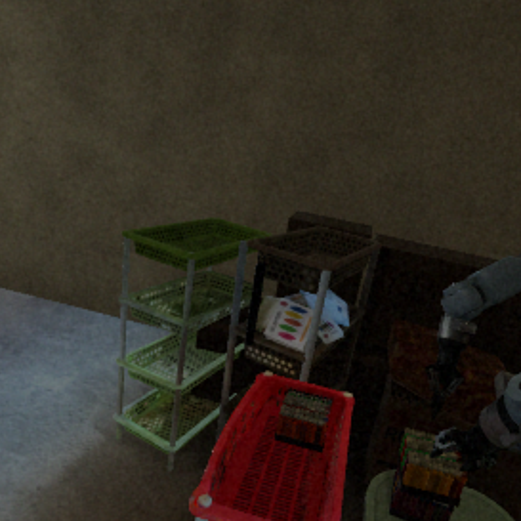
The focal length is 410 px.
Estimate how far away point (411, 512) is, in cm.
93.0
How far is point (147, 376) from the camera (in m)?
1.49
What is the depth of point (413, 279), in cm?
162.3
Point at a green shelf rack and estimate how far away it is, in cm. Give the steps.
Pixel: (176, 243)
Edges: (138, 436), (200, 219)
Apparent size = √((200 - 138)² + (436 - 219)²) = 226 px
Real size ≈ 90.1 cm
Depth = focal length × real size / apparent size = 410 × 90.1 / 226 = 163.5 cm
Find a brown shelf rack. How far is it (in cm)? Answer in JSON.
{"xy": [292, 258], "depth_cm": 113.1}
